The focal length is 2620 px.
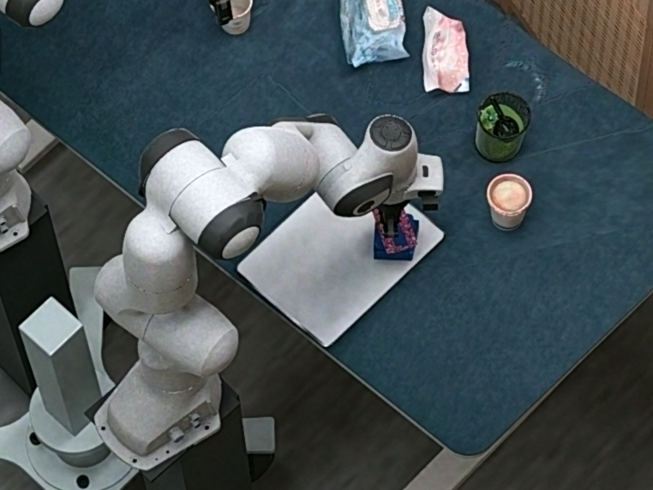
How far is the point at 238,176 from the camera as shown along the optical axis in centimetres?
387.9

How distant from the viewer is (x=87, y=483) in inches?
193.84

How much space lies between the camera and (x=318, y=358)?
17.257ft

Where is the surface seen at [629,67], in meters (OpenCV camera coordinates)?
(0.584, -0.343, 5.052)

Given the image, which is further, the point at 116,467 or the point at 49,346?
the point at 116,467

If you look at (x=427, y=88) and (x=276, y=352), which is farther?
(x=276, y=352)

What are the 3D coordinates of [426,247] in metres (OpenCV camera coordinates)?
(0.174, 0.004, 4.560)

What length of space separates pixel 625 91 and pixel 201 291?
94.7 centimetres

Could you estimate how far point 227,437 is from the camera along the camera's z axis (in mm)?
4571

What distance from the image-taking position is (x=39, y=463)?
4955mm

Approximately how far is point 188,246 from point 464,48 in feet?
3.151

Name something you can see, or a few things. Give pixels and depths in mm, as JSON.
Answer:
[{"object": "white paper cup", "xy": [512, 220], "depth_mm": 4527}, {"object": "green pen holder", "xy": [499, 152], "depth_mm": 4596}, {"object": "light blue wet wipes pack", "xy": [365, 0], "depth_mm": 4707}]

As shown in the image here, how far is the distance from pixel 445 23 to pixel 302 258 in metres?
0.515

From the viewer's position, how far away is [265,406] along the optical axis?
205.48 inches

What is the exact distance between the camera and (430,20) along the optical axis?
473.1 centimetres

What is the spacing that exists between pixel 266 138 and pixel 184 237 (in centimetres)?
19.1

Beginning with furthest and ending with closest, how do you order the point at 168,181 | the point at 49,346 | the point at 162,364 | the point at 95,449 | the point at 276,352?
1. the point at 276,352
2. the point at 95,449
3. the point at 49,346
4. the point at 162,364
5. the point at 168,181

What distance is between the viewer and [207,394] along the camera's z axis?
14.312ft
